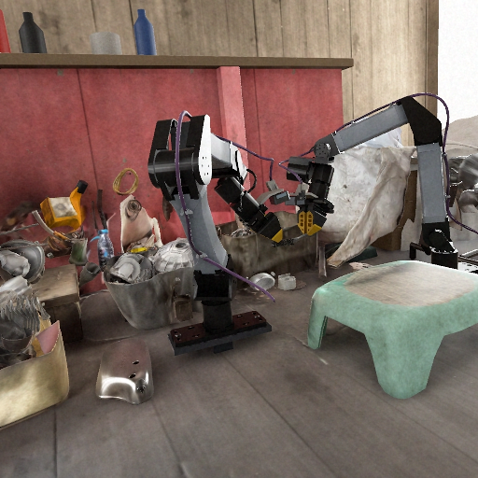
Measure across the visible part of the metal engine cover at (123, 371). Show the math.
Real span ≈ 10.7 cm
Endpoints: (98, 371), (152, 371)
Span in the image = 152 - 98 = 54 px
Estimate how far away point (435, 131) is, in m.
0.914
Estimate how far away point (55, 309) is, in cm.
90.7
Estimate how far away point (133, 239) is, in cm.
133.0
